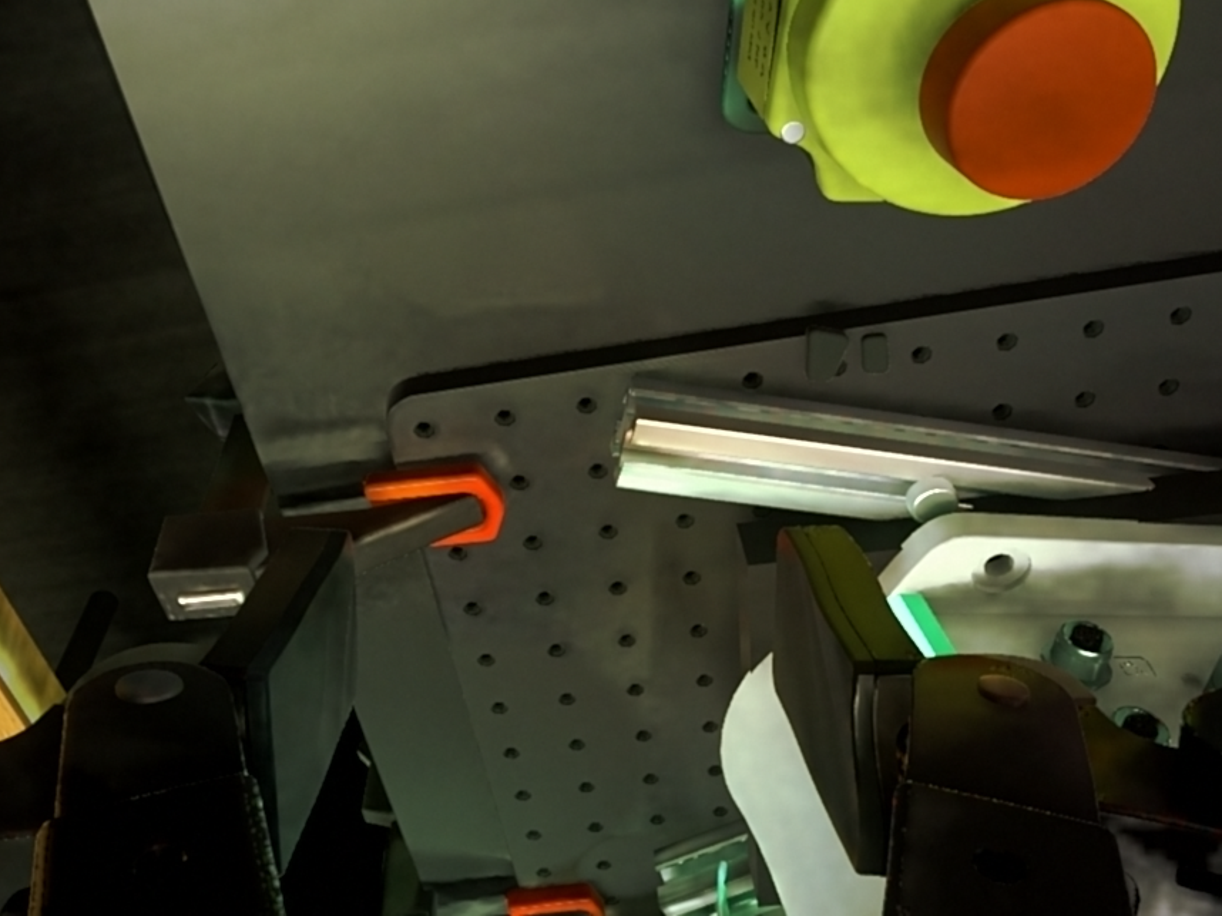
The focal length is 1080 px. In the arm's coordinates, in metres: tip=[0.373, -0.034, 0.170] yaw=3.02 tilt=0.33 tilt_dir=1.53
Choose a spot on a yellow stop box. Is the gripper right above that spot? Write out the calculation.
Yellow stop box: pixel (913, 27)
Spot straight below the gripper: (535, 111)
Error right in the image ≈ 0.077 m
Error up in the image ≈ 0.038 m
Image right, in the arm's axes = (cos(yaw), sin(yaw)) = (cos(3.02), sin(3.02)) = (-0.993, 0.121)
Image up, in the arm's axes = (-sin(yaw), cos(yaw)) = (-0.121, -0.993)
Move = error right · image right + error up · image up = 0.077 · (-0.993, 0.121) + 0.038 · (-0.121, -0.993) = (-0.081, -0.028) m
New position = tip + move = (0.373, -0.034) + (-0.081, -0.028) = (0.292, -0.062) m
Distance to move = √((-0.081)² + (-0.028)²) = 0.086 m
Lined up (within 0.02 m)? 0.086 ≥ 0.02, so no
